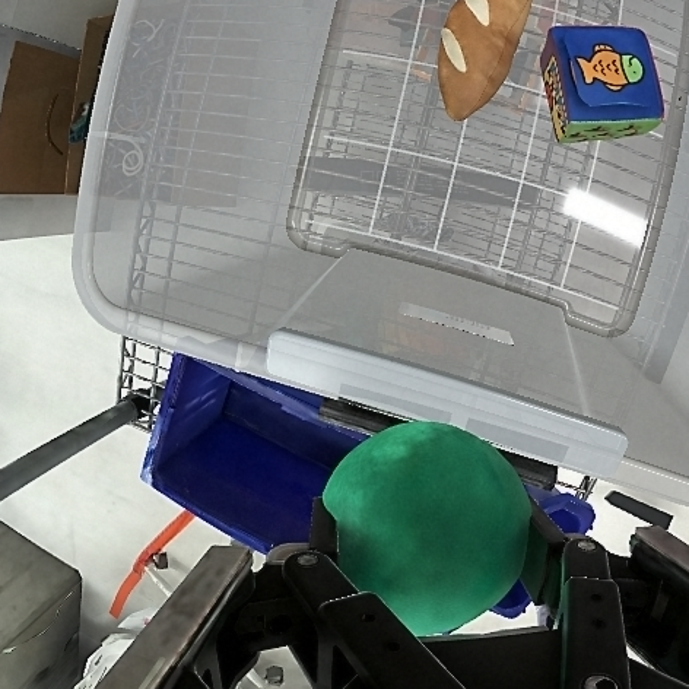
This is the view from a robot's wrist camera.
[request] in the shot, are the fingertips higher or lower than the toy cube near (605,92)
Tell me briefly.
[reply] The fingertips are lower in the shot.
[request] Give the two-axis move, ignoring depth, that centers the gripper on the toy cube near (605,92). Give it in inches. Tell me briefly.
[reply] Slide 6.3 inches right and 8.7 inches up.
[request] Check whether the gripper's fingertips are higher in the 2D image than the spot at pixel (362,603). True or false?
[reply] True.
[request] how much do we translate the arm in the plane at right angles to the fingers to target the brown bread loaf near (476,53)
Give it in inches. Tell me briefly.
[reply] Just 3.2 inches right and 10.2 inches up.
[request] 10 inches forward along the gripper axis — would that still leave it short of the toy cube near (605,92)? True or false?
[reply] False
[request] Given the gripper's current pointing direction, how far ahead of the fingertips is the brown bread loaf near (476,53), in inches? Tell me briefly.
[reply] It's 8.1 inches.
